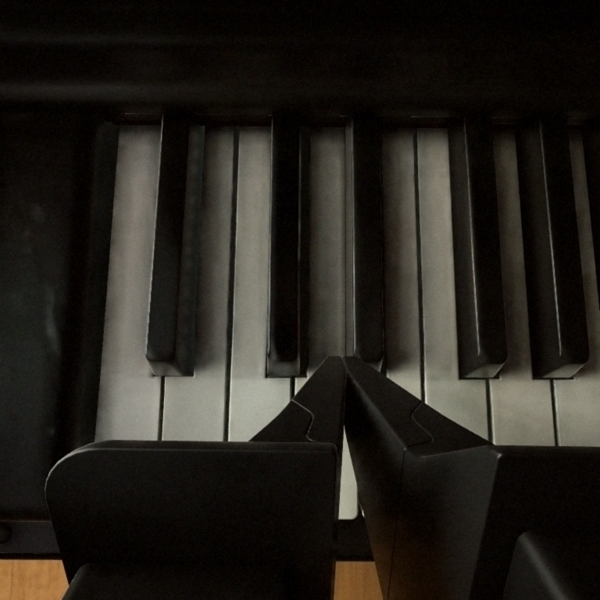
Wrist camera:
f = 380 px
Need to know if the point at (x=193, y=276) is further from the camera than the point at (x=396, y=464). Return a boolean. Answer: true
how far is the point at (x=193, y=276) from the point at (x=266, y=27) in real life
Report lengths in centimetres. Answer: about 8.4cm
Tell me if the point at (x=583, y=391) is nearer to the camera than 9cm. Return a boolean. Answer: false
